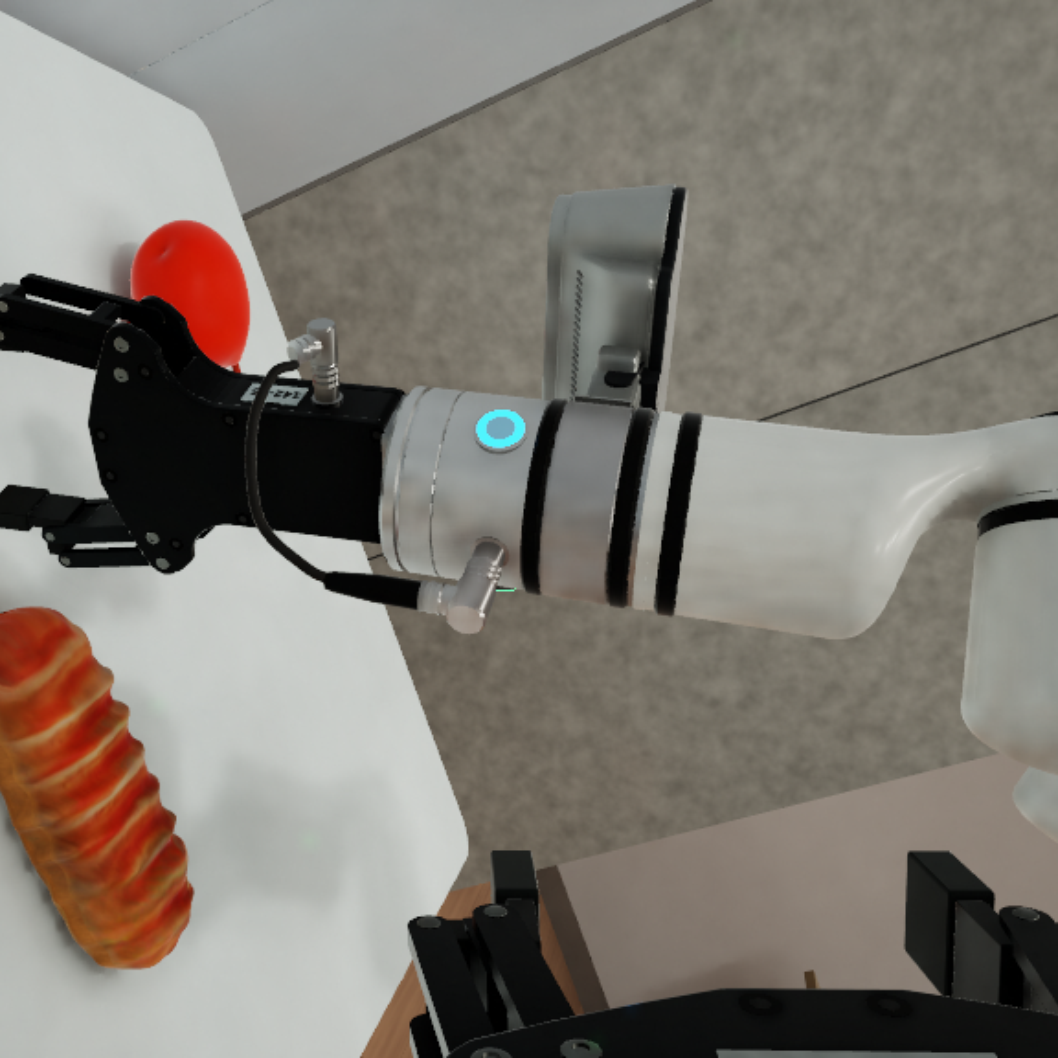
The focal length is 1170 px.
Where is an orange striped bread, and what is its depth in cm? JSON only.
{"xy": [50, 752], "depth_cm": 42.2}
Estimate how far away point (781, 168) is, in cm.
105.5
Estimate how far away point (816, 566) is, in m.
0.297
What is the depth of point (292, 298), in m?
1.168
